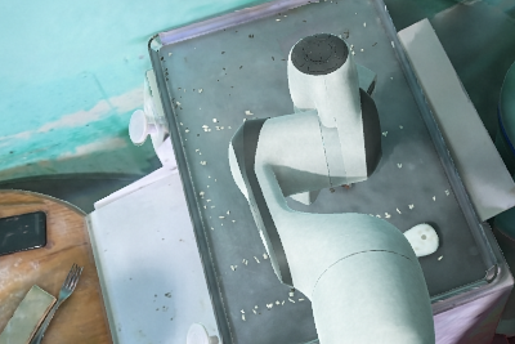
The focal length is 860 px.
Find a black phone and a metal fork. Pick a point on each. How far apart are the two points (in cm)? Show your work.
Black phone: at (12, 235), depth ≈ 156.9 cm
Metal fork: at (67, 293), depth ≈ 151.6 cm
Offset across the image ≈ 15.2 cm
Depth offset = 156.9 - 151.6 = 5.3 cm
Straight-line distance = sqrt(offset across the image^2 + depth offset^2) = sqrt(15.2^2 + 5.3^2) = 16.1 cm
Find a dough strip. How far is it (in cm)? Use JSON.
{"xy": [13, 334], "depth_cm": 147.6}
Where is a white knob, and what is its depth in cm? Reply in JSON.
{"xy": [135, 128], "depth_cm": 142.7}
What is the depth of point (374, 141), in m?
1.007
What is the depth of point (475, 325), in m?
1.392
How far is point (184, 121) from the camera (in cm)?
140.6
